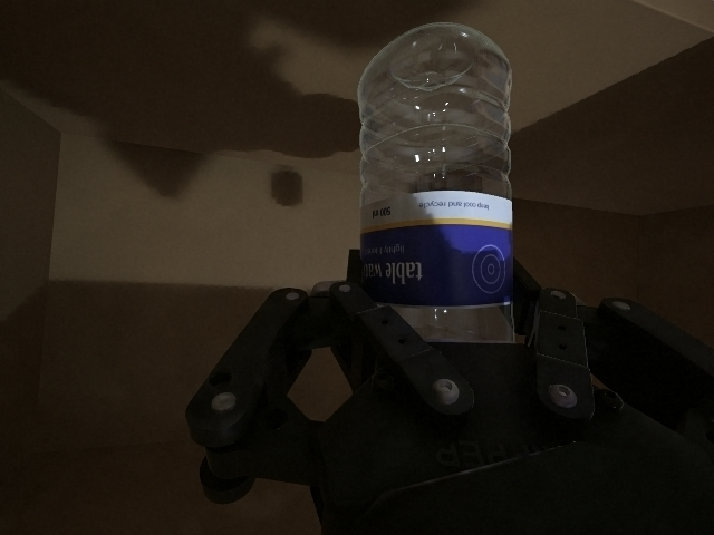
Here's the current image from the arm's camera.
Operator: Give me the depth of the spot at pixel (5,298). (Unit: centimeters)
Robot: 27.6
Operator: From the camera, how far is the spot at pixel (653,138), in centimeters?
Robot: 28.6
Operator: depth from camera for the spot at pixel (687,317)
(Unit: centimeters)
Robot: 50.0
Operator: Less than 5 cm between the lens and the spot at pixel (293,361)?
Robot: no
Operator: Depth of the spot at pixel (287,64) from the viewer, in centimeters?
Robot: 21.0
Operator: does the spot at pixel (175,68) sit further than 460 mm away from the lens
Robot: no
